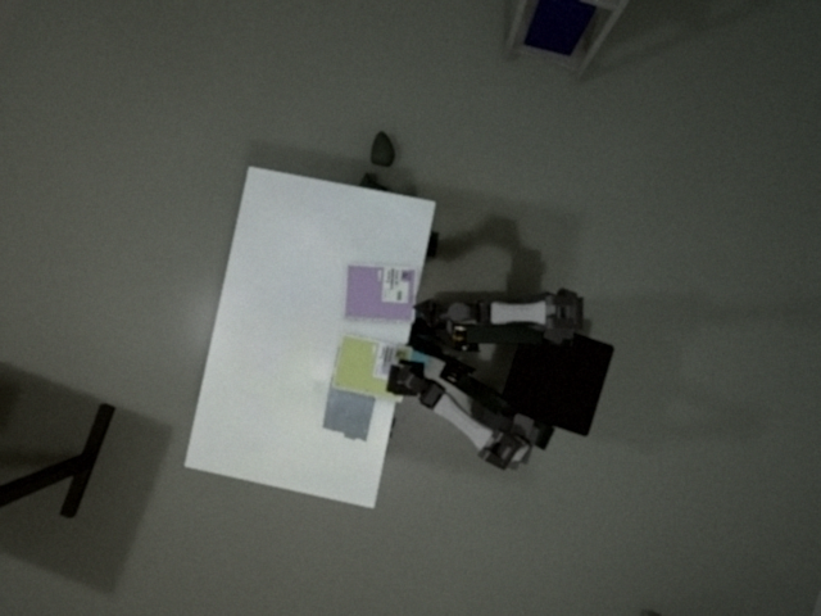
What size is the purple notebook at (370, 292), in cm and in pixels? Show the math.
Real size: about 25.9 cm
Endpoints: (345, 291), (415, 295)
Size in the image = sqrt((415 - 345)^2 + (295 - 291)^2) = 70 px
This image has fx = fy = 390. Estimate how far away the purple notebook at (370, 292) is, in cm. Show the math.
Depth = focal length * real size / size in the image = 390 * 25.9 / 70 = 144.3 cm
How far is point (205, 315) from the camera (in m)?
2.225
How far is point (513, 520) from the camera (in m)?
2.132
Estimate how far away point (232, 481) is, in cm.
218.8
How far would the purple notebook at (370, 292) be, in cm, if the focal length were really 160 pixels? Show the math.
Depth = focal length * real size / size in the image = 160 * 25.9 / 70 = 59.2 cm
